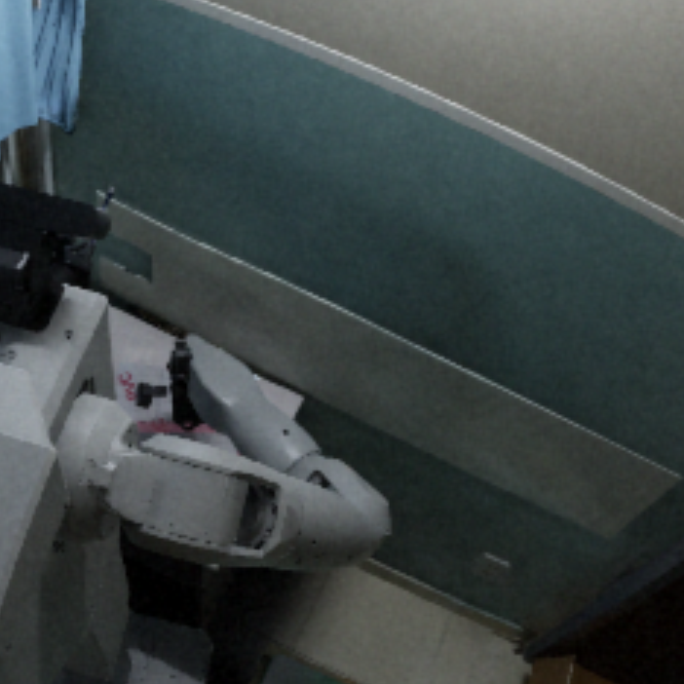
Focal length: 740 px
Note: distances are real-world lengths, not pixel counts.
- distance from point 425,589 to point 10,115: 170 centimetres.
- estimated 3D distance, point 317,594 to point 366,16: 167 centimetres.
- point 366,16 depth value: 98 centimetres.
